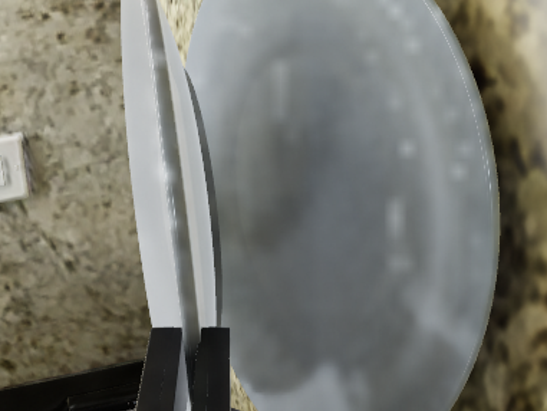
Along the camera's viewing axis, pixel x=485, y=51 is 0.123 meters out.
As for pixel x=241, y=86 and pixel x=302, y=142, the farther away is pixel x=241, y=86.
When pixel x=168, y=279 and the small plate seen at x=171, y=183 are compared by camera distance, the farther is pixel x=168, y=279.
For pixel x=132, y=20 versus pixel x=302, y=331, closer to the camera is pixel x=132, y=20.
